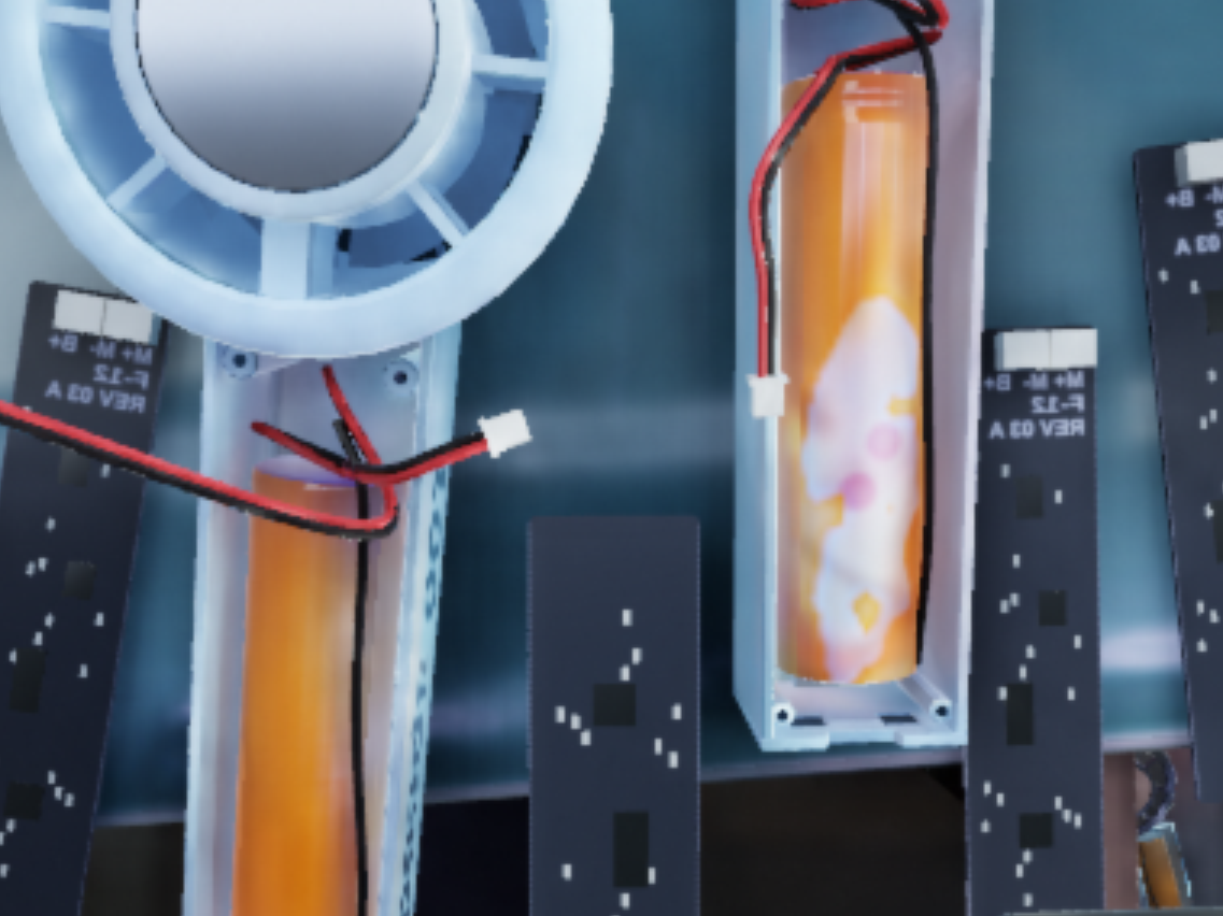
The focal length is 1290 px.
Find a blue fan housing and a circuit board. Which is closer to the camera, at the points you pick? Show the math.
Blue fan housing: pixel (230, 4), depth: about 11.7 cm
Circuit board: pixel (614, 624), depth: about 14.9 cm
Comparison: 11.7 < 14.9
Closer to the camera: blue fan housing
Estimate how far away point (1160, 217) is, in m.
0.18
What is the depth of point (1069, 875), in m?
0.19
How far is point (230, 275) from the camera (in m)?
0.13
